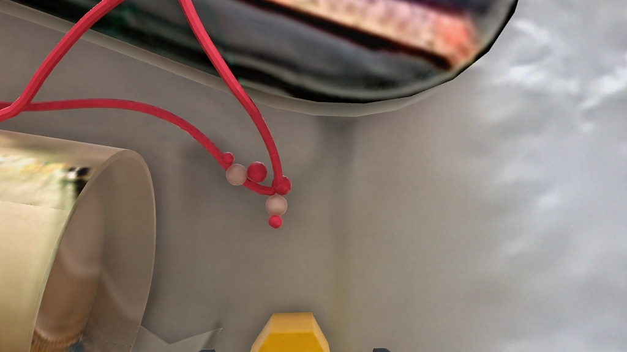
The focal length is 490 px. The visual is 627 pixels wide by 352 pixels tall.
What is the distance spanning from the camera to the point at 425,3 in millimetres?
98

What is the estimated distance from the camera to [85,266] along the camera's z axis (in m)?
0.130

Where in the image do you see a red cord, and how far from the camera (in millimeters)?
(10, 111), 92 millimeters

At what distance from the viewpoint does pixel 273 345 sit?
0.407ft

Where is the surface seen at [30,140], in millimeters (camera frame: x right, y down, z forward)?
(-58, -7, 100)

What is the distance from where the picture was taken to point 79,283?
12.7cm

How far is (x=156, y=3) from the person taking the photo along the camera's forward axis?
9.1cm

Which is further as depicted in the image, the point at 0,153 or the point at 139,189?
the point at 139,189

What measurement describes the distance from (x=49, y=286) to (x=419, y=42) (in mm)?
97

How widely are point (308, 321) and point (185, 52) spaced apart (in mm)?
80

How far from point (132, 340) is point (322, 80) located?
91 mm

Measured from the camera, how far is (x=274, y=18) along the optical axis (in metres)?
0.093

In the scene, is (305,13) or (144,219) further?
(144,219)

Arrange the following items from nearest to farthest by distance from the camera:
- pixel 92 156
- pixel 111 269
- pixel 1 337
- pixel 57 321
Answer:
pixel 1 337 < pixel 92 156 < pixel 57 321 < pixel 111 269

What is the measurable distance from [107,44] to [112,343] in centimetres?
8.1

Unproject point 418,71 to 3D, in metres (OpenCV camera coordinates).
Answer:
(0.021, -0.021, 0.096)

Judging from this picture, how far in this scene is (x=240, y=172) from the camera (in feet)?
0.360

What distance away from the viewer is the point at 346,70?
0.094m
